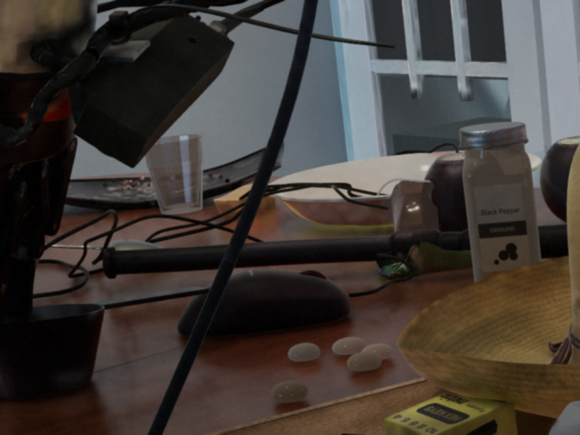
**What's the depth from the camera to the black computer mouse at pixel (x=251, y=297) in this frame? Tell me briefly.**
Roughly 1.42 m from the viewpoint.

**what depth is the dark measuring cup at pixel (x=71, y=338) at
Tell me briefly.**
Roughly 1.30 m from the viewpoint.

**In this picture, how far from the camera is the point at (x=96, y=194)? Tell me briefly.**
2.04 m or so.

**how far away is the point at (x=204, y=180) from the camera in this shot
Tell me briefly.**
About 2.04 m from the camera.

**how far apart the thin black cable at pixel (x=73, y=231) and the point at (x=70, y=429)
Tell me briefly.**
~0.37 m

